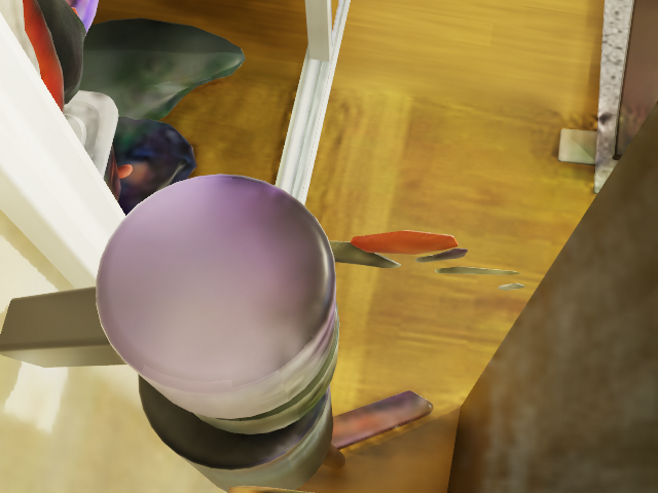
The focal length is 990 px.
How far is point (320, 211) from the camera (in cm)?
202.2
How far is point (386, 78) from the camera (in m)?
2.12
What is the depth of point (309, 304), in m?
0.34
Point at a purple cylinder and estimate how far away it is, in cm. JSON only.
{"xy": [246, 280], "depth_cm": 34.2}
